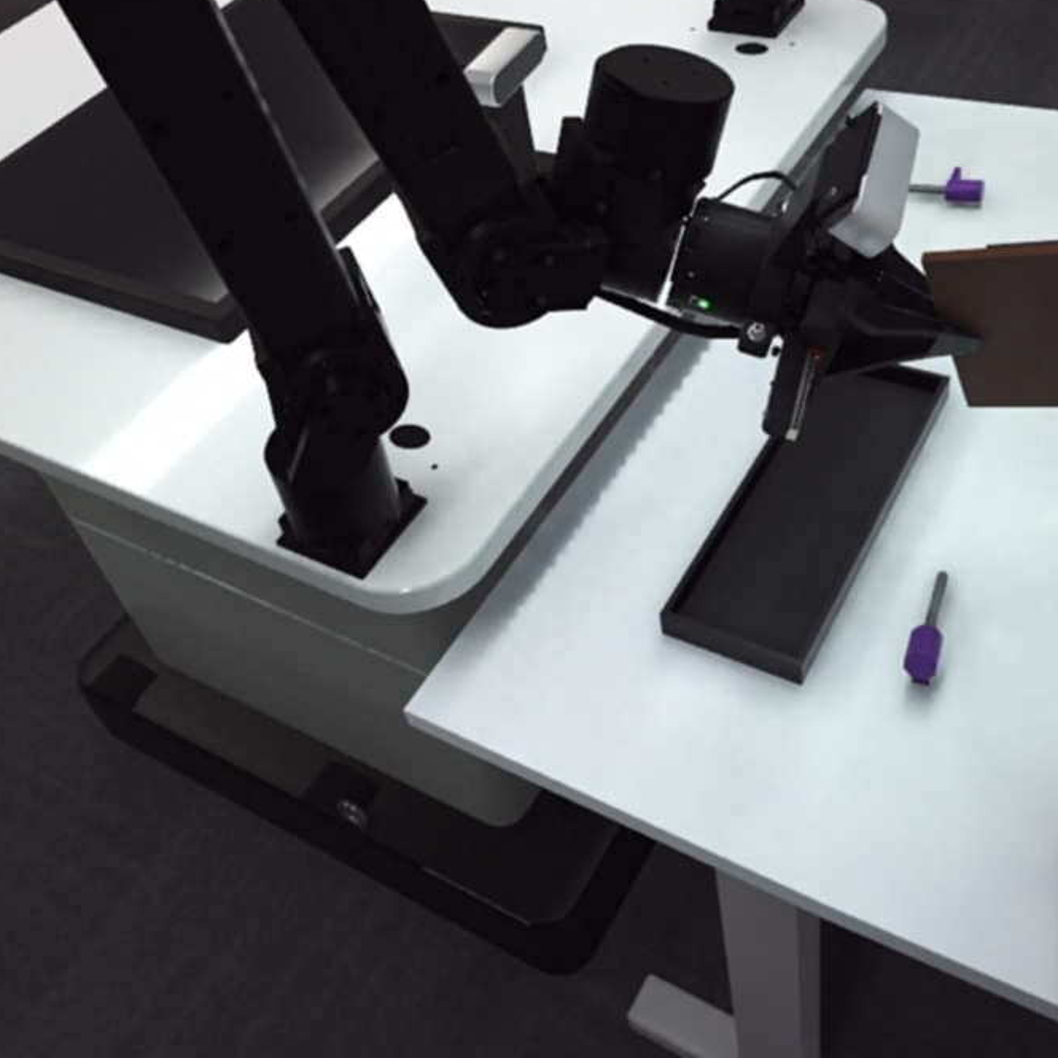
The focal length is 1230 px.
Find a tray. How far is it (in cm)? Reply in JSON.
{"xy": [780, 624], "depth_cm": 68.2}
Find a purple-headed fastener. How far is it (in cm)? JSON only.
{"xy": [918, 646], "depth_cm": 61.7}
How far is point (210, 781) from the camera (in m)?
1.44
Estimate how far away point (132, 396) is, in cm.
79.7
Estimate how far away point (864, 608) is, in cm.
68.6
